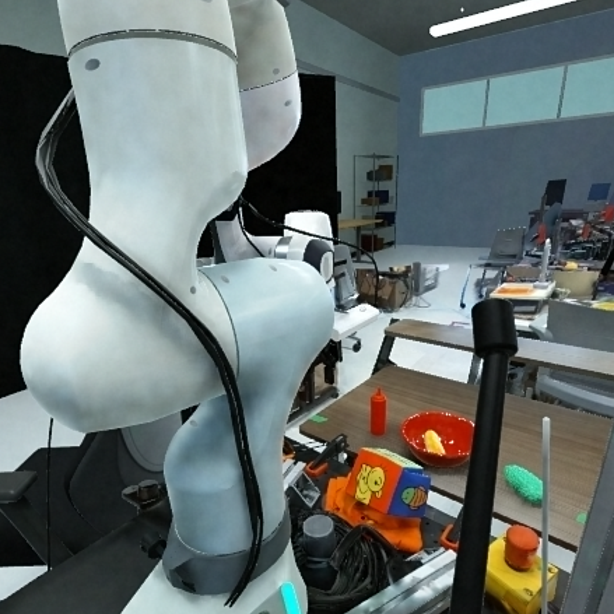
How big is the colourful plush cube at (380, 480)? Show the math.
Physical size ≈ 11.7 cm
Edges: (352, 469), (427, 499)
Size in pixels = √((427 − 352)² + (499 − 469)²) = 81 px
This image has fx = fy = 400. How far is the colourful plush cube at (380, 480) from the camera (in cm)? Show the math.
Depth = focal length × physical size / size in pixels = 400 × 11.7 / 81 = 57.8 cm
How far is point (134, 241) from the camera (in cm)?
25.7
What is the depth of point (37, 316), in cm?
25.9
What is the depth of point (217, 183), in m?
0.272
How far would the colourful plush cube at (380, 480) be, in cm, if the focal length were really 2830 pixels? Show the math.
Depth = focal length × physical size / size in pixels = 2830 × 11.7 / 81 = 408.8 cm
